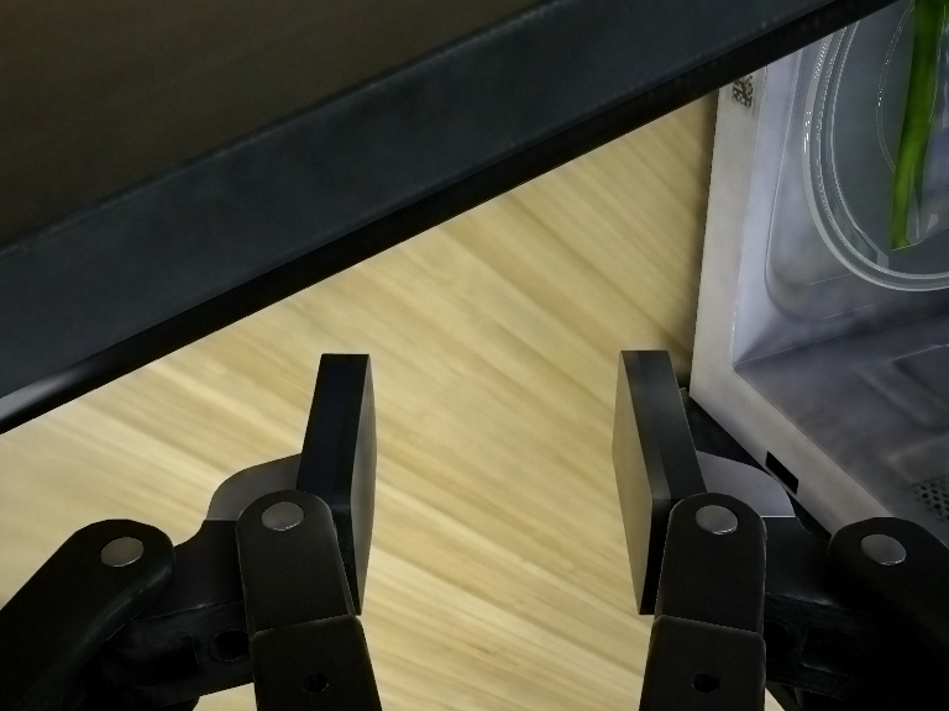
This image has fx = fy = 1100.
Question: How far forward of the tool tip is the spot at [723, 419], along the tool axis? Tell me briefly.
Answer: About 323 mm.

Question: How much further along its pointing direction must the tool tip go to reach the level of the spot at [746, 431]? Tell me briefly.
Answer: The spot at [746, 431]: 304 mm.

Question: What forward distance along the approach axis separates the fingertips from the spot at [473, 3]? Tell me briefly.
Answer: That'd be 50 mm.

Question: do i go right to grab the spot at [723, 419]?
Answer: Yes

